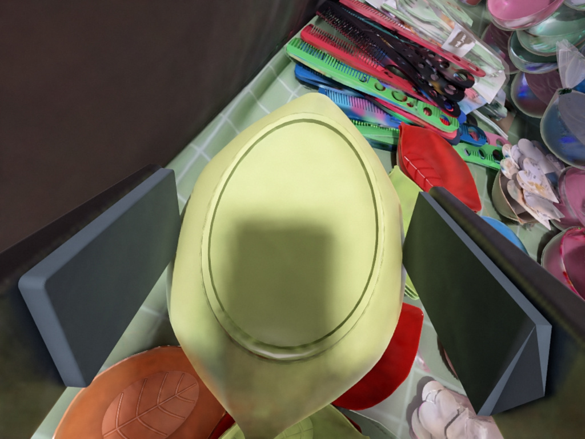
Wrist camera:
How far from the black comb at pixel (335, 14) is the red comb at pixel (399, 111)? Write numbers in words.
thirteen centimetres
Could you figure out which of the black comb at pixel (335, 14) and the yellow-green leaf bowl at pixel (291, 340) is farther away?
the black comb
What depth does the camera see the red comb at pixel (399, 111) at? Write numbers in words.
thirty-two centimetres
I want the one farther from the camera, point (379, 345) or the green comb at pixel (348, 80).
the green comb at pixel (348, 80)
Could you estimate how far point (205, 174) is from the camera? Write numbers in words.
eight centimetres
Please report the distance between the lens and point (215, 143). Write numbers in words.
twenty-six centimetres
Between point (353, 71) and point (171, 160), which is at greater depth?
point (353, 71)
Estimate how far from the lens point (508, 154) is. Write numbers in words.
thirty-four centimetres
